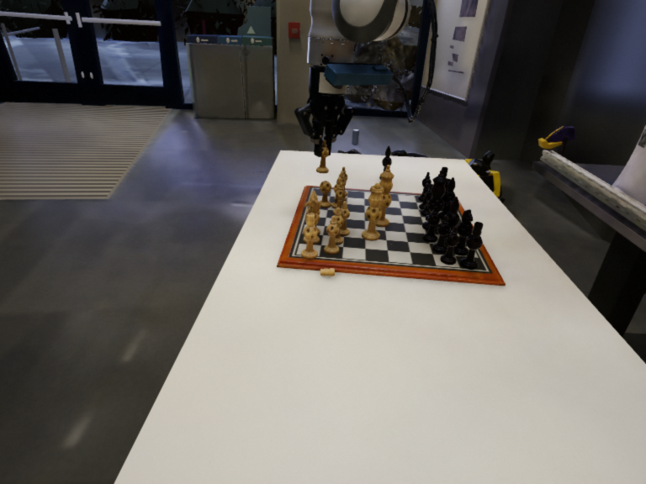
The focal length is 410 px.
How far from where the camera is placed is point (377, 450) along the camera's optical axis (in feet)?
1.301

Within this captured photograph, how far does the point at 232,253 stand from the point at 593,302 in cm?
78.0

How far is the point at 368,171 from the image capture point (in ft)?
3.776

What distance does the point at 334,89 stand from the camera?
0.776 m

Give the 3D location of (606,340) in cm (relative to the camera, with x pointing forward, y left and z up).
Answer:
(55.6, -38.6, -13.5)

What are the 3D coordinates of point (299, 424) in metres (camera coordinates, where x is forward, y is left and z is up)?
(0.418, 0.024, -0.188)

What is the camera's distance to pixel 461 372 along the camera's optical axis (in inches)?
19.38

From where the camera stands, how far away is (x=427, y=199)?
0.853m

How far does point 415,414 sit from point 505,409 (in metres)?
0.102

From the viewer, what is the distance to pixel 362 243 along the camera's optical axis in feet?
2.451

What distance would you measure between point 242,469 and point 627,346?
20.40 inches

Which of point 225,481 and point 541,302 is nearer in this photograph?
point 225,481

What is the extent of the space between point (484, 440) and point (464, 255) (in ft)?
1.204

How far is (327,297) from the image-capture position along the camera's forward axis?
24.27 inches

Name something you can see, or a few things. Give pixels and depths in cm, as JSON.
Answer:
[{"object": "small tan pawn", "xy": [328, 249], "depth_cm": 70.4}, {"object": "black pawn", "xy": [428, 238], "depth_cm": 76.1}, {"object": "black rook", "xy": [468, 262], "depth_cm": 68.3}, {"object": "tan rook", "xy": [312, 231], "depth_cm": 66.7}]

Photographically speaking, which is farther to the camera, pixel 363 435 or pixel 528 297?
pixel 528 297

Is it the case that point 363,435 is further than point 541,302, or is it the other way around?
point 541,302

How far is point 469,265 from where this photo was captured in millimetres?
679
